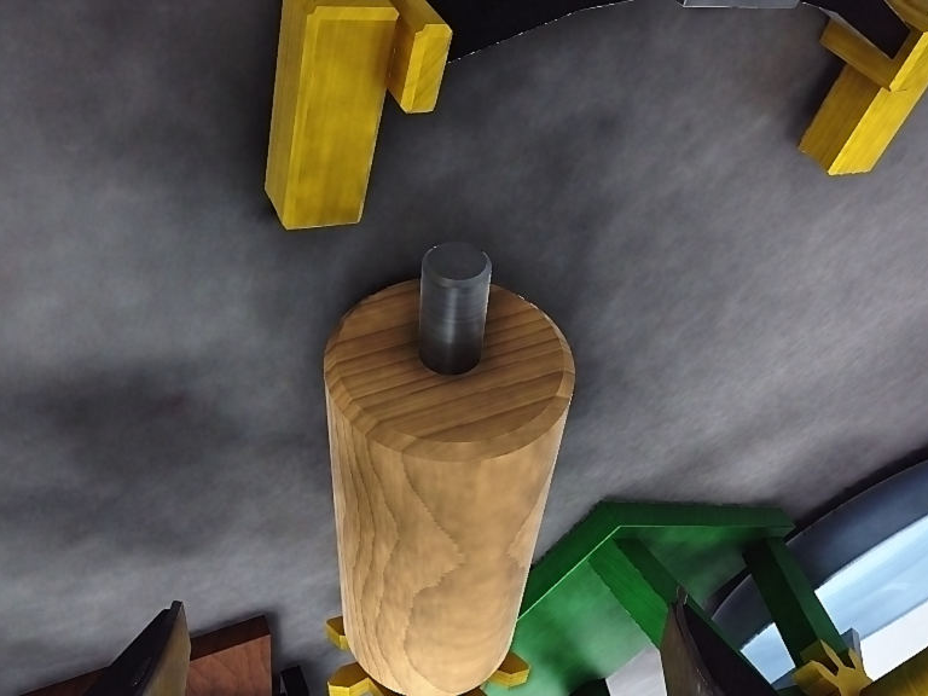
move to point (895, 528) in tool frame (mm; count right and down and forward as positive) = (+184, +115, +155)
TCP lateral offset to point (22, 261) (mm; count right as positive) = -55
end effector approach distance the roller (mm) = 7
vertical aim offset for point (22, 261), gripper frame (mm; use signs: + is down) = -55
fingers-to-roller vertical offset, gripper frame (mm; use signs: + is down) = -31
